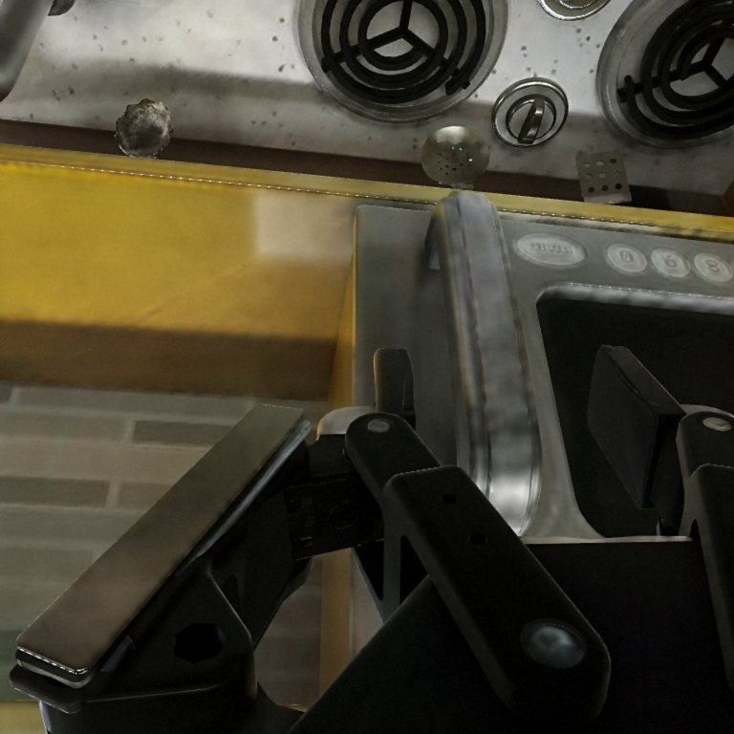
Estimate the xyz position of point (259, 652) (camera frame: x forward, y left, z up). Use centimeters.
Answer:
(27.6, 4.3, -11.4)

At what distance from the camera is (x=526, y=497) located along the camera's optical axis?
15.4cm

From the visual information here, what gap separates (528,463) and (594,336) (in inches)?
3.71

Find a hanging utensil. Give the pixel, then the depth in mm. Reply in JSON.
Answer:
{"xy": [603, 157], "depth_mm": 449}

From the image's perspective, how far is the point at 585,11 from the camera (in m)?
0.433

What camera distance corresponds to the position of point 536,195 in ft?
1.716

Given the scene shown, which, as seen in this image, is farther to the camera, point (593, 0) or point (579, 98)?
point (579, 98)

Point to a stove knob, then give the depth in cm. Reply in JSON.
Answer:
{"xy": [528, 127], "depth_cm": 48.1}

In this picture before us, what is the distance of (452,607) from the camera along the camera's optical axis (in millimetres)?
82

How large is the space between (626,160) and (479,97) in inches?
5.13

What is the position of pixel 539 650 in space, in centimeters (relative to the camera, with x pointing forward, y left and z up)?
(7.1, -1.8, -2.9)

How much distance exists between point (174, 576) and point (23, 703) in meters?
0.081

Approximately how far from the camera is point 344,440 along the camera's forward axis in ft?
0.425

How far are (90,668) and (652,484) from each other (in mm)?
107

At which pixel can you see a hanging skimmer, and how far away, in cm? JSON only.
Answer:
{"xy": [437, 140], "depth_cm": 44.5}

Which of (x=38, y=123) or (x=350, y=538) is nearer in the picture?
(x=350, y=538)

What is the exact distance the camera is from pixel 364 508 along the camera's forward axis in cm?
12.2

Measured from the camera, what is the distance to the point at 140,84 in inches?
18.71

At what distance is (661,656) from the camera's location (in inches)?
3.08

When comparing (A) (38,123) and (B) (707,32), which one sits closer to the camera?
(B) (707,32)
